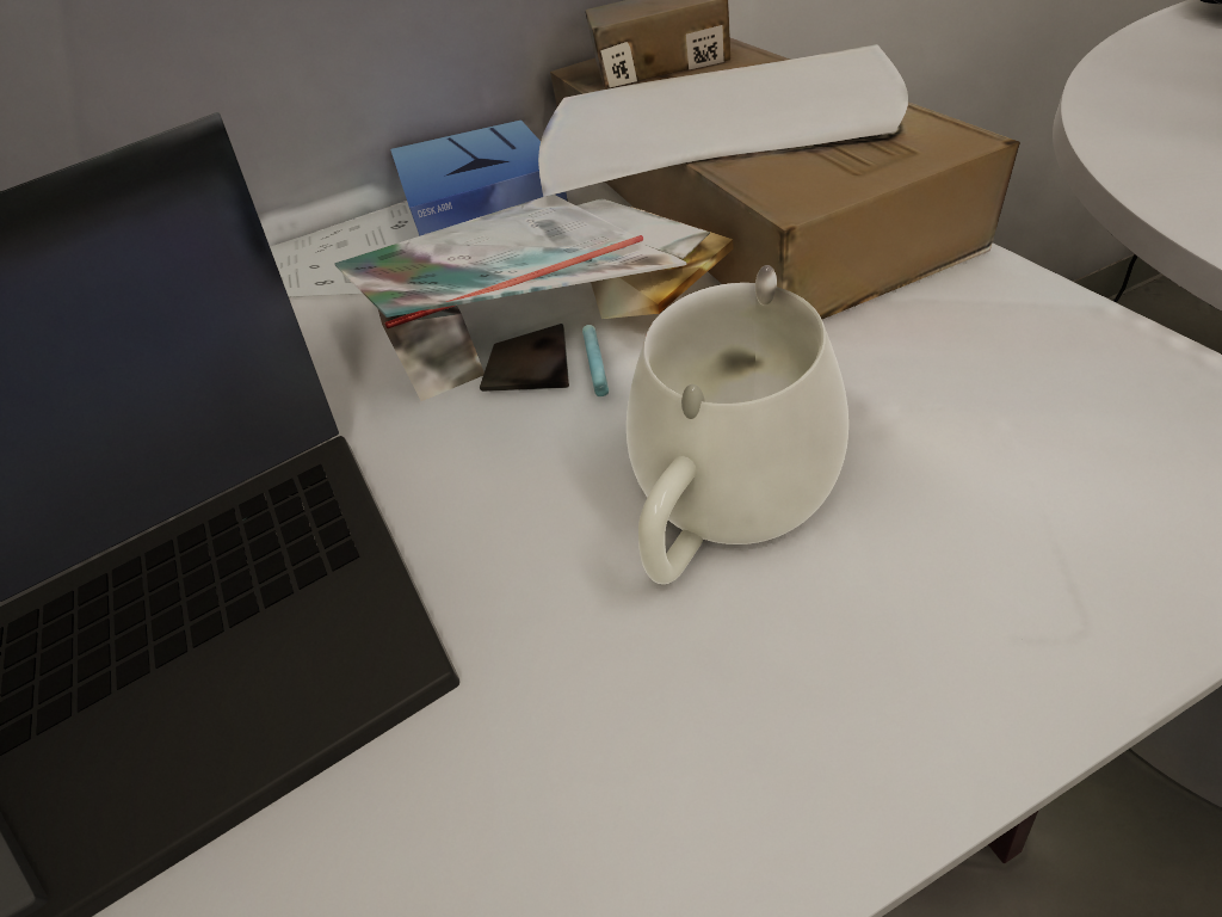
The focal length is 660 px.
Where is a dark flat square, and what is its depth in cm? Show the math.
Pixel: (534, 357)
Edge pixels: (488, 360), (566, 355)
Size in pixels = √((566 − 488)² + (360 − 355)²) = 78 px
Actual size ≈ 6.1 cm
Distance from the camera = focal length × actual size / size in pixels = 660 × 6.1 / 78 = 51.6 cm
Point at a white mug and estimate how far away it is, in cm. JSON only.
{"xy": [754, 385], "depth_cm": 40.8}
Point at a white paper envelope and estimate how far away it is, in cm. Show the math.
Pixel: (608, 129)
Edge pixels: (539, 149), (904, 83)
Size in pixels = √((904 − 539)² + (149 − 83)²) = 371 px
Actual size ≈ 28.3 cm
Distance from the camera = focal length × actual size / size in pixels = 660 × 28.3 / 371 = 50.3 cm
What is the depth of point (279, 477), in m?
0.431
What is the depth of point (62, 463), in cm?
38.8
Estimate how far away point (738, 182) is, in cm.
46.7
